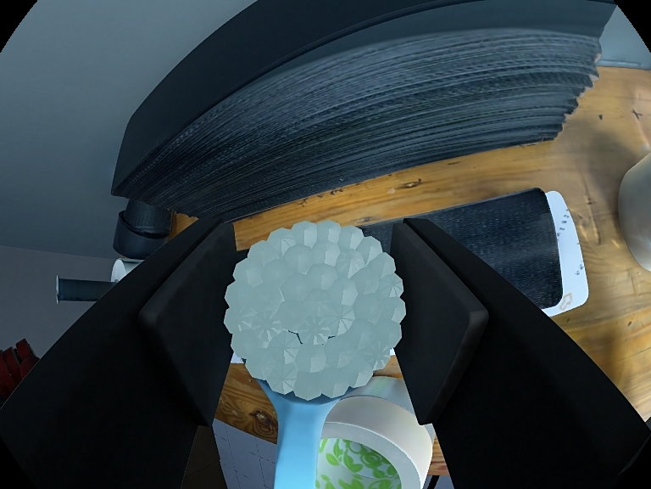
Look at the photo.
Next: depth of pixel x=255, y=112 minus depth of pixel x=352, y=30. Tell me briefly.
I'd say 5.8 centimetres.

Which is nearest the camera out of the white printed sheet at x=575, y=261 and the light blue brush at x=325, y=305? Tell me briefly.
Pretty sure it's the light blue brush.

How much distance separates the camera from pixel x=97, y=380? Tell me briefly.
Depth: 1.6 centimetres.

